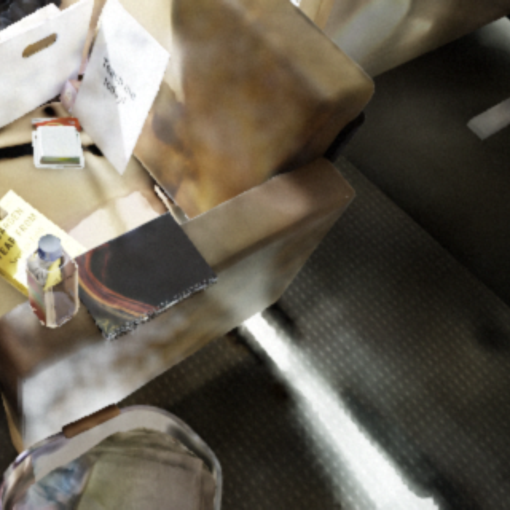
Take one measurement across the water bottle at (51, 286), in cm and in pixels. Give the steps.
Real size ≈ 7.3 cm
Edges: (27, 288), (77, 285)
Size in pixels = √((77 - 27)² + (288 - 285)²) = 50 px
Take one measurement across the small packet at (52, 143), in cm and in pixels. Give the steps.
Real size ≈ 10.3 cm
Edges: (33, 144), (80, 142)
Size in pixels = √((80 - 33)² + (144 - 142)²) = 47 px
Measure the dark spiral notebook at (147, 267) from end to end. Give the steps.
Real size ≈ 21.4 cm
Edges: (84, 304), (192, 243)
Size in pixels = √((192 - 84)² + (304 - 243)²) = 124 px
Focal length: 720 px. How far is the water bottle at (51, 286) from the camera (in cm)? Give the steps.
Depth = focal length · real size / size in pixels = 720 · 7.3 / 50 = 105.1 cm
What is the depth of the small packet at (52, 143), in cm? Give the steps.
Depth = focal length · real size / size in pixels = 720 · 10.3 / 47 = 157.8 cm
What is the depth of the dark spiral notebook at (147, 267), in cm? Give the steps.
Depth = focal length · real size / size in pixels = 720 · 21.4 / 124 = 124.3 cm
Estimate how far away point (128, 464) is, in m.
1.385
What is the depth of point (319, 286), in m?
2.098
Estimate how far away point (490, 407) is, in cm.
198.5
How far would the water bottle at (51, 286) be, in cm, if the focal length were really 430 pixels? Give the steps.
Depth = focal length · real size / size in pixels = 430 · 7.3 / 50 = 62.8 cm
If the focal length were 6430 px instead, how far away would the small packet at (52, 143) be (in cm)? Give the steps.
Depth = focal length · real size / size in pixels = 6430 · 10.3 / 47 = 1409.1 cm
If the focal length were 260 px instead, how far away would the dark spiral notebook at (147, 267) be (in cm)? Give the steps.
Depth = focal length · real size / size in pixels = 260 · 21.4 / 124 = 44.9 cm
